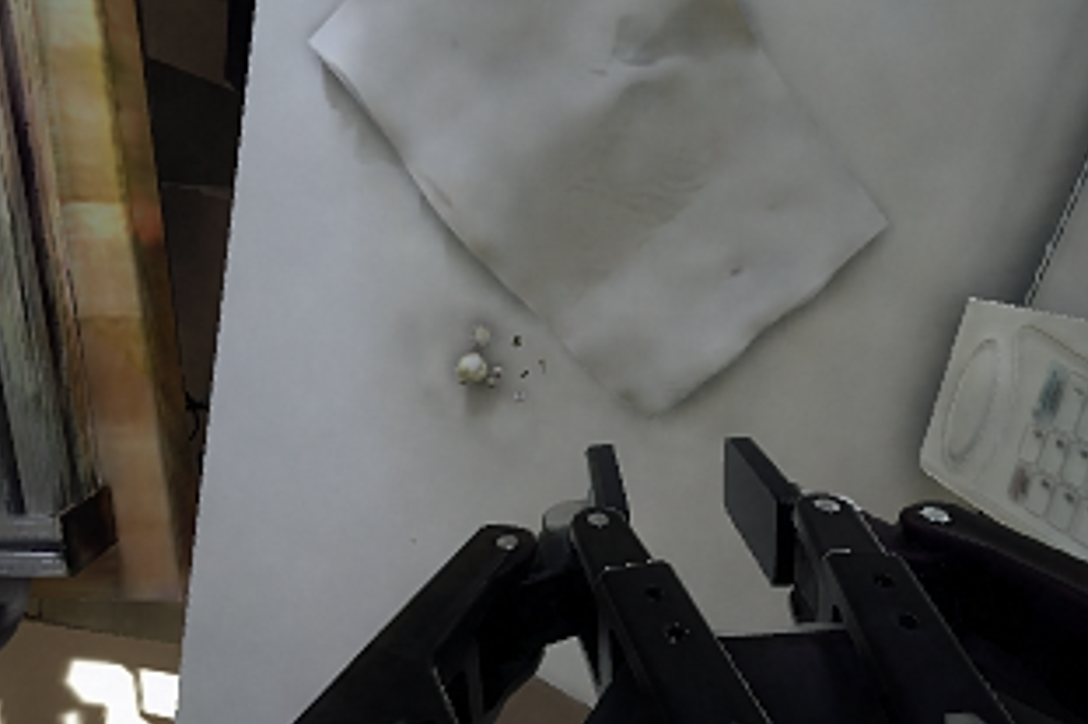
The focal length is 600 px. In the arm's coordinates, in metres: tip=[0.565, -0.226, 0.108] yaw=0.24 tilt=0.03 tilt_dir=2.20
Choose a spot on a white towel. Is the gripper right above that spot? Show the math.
White towel: pixel (512, 47)
Going straight down, the gripper lands at: (604, 339)
Offset right in the image ≈ -0.042 m
Offset up in the image ≈ 0.155 m
Image right, in the arm's axes = (cos(yaw), sin(yaw)) = (cos(0.24), sin(0.24)) = (0.971, 0.238)
Image up, in the arm's axes = (-sin(yaw), cos(yaw)) = (-0.238, 0.971)
Move = offset right × image right + offset up × image up = -0.042 × (0.971, 0.238) + 0.155 × (-0.238, 0.971) = (-0.078, 0.141) m
Goal = tip + move = (0.565, -0.226) + (-0.078, 0.141) = (0.487, -0.085) m
Length of the move = √((-0.078)² + 0.141²) = 0.161 m
Lined up (within 0.02 m)? 0.161 ≥ 0.02, so no
